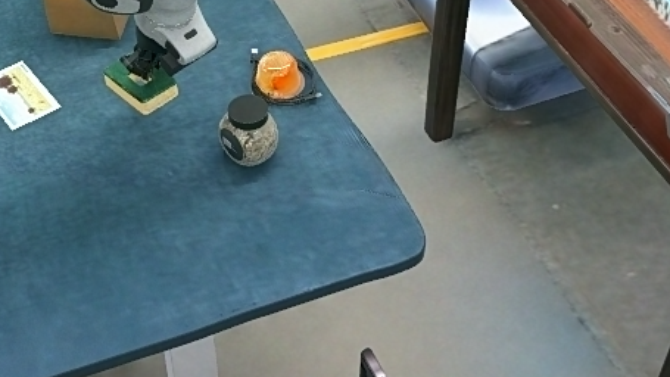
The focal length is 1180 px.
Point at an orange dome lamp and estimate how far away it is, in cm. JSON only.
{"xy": [281, 83], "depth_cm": 198.7}
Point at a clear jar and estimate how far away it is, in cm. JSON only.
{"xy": [255, 142], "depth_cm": 184.7}
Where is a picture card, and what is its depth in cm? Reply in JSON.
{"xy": [9, 84], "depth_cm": 204.1}
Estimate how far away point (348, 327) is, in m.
2.58
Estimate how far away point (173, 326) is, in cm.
169.1
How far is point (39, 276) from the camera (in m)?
1.76
